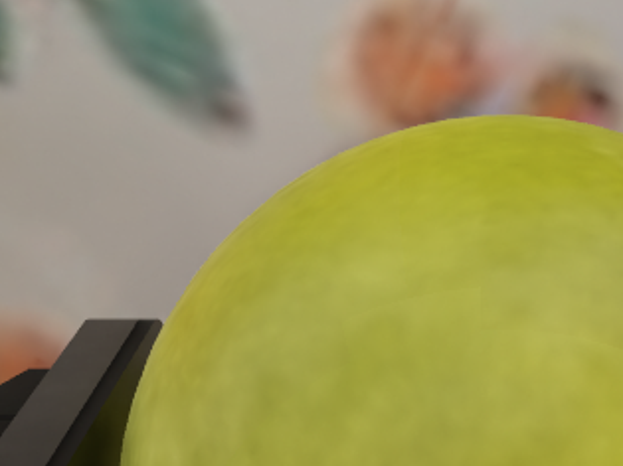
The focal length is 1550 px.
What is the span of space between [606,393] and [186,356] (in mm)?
34

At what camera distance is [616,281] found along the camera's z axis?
111 mm

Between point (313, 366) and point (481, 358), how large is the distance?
0.041 feet

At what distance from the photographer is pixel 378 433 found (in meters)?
0.11

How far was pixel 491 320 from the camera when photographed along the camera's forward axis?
0.358 ft

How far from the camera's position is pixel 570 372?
10.7cm

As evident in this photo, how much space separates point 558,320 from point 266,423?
22 millimetres

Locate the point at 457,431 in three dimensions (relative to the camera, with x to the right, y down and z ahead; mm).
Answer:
(10, 13, 106)

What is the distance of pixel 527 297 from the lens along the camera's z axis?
110 millimetres

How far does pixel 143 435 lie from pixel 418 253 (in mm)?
28

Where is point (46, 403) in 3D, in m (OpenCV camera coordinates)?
(-0.022, 0.014, 0.132)

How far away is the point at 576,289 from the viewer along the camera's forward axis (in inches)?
4.34

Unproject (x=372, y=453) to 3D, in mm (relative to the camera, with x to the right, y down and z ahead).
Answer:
(4, 15, 108)

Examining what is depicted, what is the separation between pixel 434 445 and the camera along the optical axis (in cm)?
10.7

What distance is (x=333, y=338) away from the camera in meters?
0.11

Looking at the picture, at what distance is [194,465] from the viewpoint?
0.12 metres
